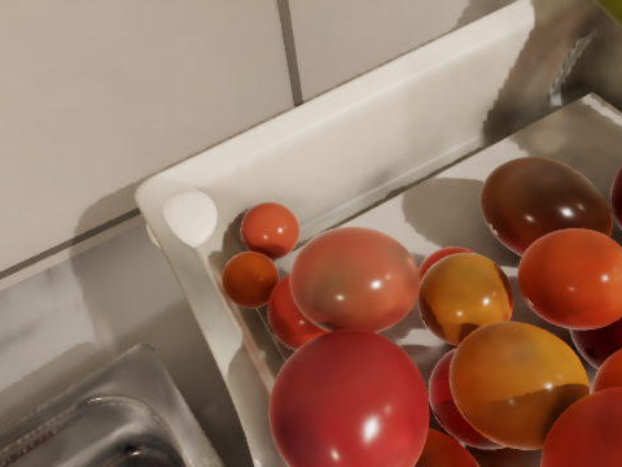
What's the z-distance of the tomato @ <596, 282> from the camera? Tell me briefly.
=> Approximately 28.8 cm.
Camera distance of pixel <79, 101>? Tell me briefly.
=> Roughly 37.5 cm.
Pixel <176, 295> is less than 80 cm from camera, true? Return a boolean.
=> true
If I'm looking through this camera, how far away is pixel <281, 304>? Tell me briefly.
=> Around 35.7 cm.
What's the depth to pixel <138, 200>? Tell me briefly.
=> 36.6 cm, roughly.
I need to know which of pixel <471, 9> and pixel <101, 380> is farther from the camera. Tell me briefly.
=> pixel <471, 9>
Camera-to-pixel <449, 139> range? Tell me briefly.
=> Pixel <449, 139> sits about 48.5 cm away.
